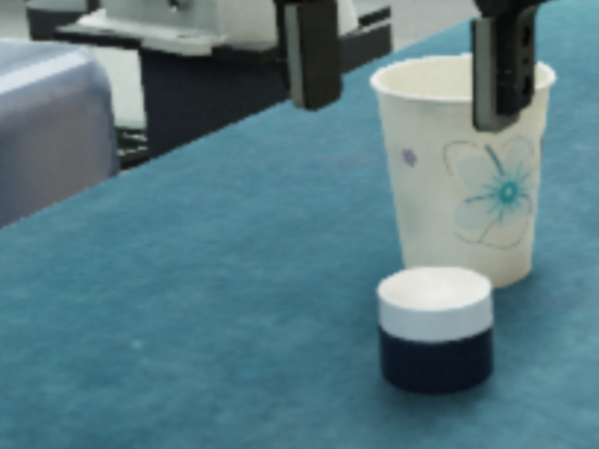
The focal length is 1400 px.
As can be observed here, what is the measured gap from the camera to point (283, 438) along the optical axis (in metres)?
0.466

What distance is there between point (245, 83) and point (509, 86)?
59.9cm

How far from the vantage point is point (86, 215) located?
2.284 ft

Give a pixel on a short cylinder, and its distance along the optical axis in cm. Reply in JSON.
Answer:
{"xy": [421, 365], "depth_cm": 48.1}

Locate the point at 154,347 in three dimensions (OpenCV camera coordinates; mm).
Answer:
(-55, 47, 542)

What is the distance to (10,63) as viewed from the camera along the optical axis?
2.939 feet

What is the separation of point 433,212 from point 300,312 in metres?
0.066

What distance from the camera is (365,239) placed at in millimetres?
639

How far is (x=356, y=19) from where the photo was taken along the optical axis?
1.076m

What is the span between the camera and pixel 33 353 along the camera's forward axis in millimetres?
545

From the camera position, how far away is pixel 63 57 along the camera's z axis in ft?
3.020

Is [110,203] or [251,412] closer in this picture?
[251,412]

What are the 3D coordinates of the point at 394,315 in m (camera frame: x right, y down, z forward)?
(0.033, 0.031, 0.481)

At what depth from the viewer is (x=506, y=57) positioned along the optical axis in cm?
43.5

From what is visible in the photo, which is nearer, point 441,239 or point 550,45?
point 441,239

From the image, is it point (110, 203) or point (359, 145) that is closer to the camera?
point (110, 203)

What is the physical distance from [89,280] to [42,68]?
0.320 meters

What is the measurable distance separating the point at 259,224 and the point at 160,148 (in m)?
0.441
